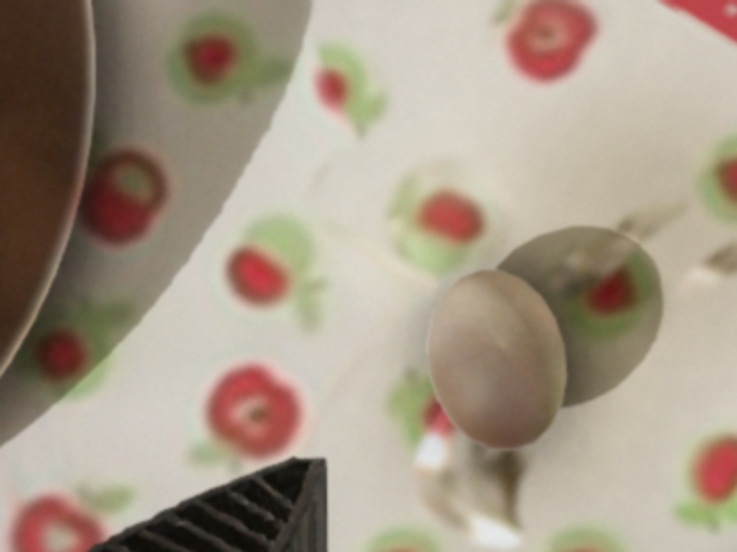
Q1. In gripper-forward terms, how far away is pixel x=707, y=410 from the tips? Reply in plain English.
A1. Pixel x=707, y=410 lies ahead of the gripper tips, along the gripper axis, by 0.07 metres.

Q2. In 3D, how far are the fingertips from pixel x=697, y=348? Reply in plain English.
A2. Pixel x=697, y=348 lies roughly 0.08 metres from the fingertips.

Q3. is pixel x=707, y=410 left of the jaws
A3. nope

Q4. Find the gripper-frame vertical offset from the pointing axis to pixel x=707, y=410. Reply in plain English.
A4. For the arm to point straight at pixel x=707, y=410, its up/down shift in the tool frame is 0.01 metres down.

